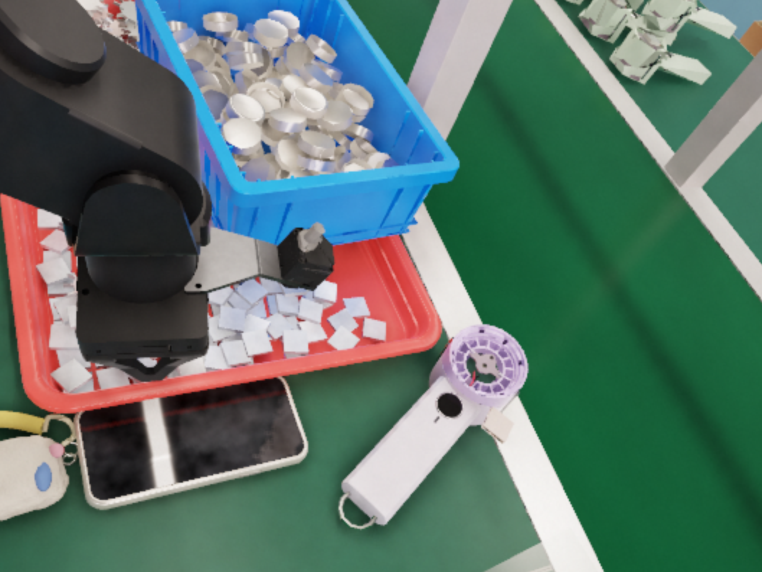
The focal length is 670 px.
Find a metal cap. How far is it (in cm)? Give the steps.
Pixel: (311, 101)
Edges: (292, 94), (326, 111)
Span in pixels = sqrt((326 - 292)^2 + (111 - 94)^2) = 38 px
True span ≈ 3.2 cm
Depth = focal length * true span / span in pixels = 670 * 3.2 / 38 = 56.4 cm
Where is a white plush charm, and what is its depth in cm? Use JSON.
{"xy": [9, 483], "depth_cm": 39.5}
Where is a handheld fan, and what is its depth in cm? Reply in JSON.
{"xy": [415, 444], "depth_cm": 48.9}
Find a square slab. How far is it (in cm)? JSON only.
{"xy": [49, 268], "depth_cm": 51.0}
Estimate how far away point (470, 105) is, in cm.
83.8
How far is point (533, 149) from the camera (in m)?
0.822
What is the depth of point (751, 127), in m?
0.799
